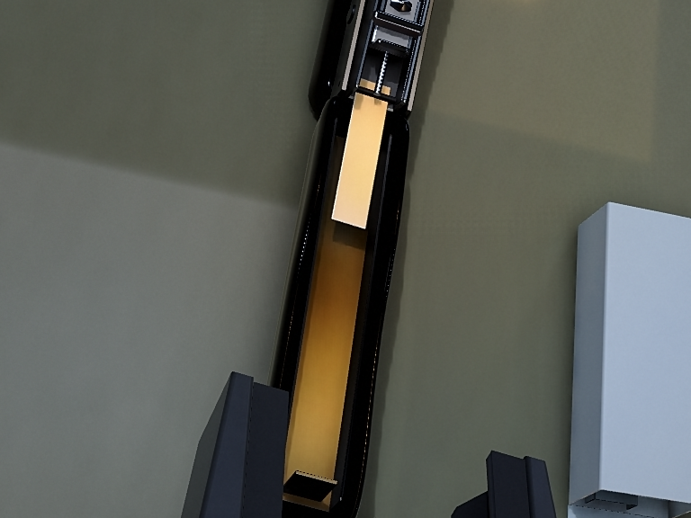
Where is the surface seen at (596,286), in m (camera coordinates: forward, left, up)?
(0.478, -0.067, -0.007)

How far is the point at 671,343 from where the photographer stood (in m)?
0.472

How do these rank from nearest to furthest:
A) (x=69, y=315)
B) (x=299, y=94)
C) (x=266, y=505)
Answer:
(x=266, y=505)
(x=69, y=315)
(x=299, y=94)

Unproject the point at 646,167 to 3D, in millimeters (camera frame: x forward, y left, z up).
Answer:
(512, -86, 26)

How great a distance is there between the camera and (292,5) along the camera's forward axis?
0.493m

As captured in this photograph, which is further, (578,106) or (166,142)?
(578,106)

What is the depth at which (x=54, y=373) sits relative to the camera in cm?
44.1

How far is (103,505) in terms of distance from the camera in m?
0.435

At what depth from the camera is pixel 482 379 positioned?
47.6cm

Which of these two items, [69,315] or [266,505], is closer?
[266,505]

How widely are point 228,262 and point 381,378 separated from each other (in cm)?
5.0

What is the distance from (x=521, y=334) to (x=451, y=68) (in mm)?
78

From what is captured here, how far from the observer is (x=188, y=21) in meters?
0.482

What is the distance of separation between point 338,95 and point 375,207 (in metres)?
0.031

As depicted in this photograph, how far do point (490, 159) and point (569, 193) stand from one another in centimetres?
2.5

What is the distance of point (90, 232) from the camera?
45.5cm

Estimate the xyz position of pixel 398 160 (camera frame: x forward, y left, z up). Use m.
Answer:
(0.466, -0.014, 0.026)

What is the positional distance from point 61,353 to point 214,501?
0.124m

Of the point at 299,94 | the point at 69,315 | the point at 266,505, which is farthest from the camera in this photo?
the point at 299,94

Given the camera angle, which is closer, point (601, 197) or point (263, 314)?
point (263, 314)

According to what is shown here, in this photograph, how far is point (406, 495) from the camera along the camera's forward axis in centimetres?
45.9

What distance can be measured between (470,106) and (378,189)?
0.161ft

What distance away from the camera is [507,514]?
357 mm
